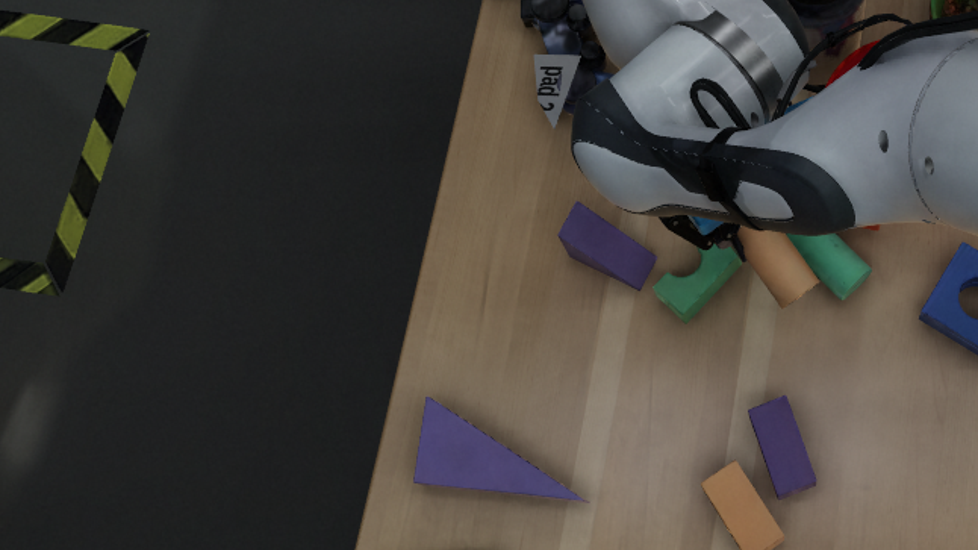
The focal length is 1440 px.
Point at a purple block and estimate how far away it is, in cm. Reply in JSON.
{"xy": [794, 468], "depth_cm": 122.9}
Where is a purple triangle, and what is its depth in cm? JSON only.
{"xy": [451, 453], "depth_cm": 125.5}
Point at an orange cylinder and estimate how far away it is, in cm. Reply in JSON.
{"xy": [777, 262], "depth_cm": 122.7}
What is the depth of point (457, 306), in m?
1.340
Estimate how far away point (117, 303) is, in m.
2.442
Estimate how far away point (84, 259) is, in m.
2.474
